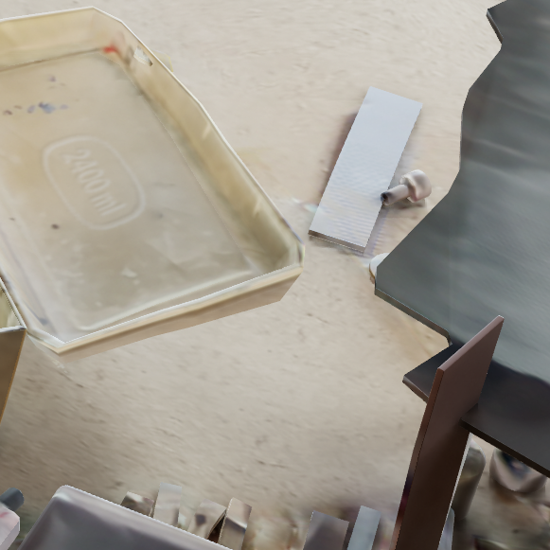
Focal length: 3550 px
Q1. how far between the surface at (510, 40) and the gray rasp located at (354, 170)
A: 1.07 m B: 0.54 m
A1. B

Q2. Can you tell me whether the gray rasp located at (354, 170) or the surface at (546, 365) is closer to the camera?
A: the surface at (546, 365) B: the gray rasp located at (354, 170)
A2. A

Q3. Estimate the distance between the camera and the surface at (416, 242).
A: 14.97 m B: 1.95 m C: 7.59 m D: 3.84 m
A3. B

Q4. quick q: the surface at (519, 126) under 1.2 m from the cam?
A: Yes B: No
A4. B

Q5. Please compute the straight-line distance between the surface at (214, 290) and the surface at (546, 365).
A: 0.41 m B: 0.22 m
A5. A

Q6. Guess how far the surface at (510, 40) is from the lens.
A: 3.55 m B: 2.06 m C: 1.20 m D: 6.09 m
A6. B

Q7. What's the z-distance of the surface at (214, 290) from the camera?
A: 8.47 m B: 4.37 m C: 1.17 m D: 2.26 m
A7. D

